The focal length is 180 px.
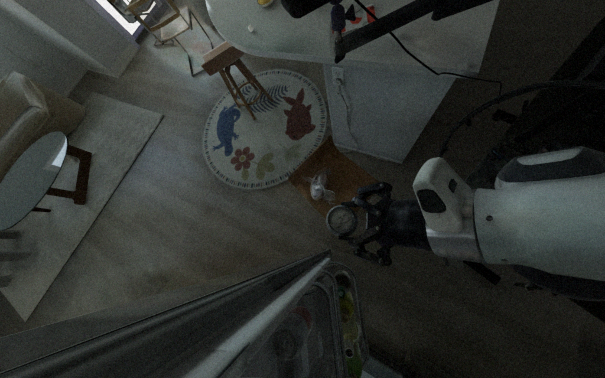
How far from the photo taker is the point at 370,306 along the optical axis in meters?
1.34

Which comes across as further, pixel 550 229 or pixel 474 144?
pixel 474 144

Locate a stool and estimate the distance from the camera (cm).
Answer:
(215, 60), 144.4 cm

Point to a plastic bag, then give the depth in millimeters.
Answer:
[316,186], 849 millimeters

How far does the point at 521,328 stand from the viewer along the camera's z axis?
112.8 centimetres

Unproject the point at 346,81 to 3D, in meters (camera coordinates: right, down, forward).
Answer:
(0.248, -0.607, 1.029)

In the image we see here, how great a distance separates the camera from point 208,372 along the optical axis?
120 mm

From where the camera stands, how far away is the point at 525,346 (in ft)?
3.62

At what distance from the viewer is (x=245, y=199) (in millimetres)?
1837

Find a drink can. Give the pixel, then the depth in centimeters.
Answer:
[337,223], 37.3 centimeters

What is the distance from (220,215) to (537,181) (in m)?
2.00

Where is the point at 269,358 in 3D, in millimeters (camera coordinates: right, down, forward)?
(-66, 336, 361)

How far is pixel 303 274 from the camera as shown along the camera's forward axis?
48.1 cm

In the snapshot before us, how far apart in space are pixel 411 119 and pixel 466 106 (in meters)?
0.95

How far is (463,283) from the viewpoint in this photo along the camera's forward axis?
1.25 metres

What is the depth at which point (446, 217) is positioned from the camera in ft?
0.67

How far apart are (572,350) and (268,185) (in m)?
2.26

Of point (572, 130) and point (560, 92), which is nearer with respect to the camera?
point (572, 130)

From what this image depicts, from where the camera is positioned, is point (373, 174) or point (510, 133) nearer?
point (510, 133)

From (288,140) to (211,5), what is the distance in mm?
1118
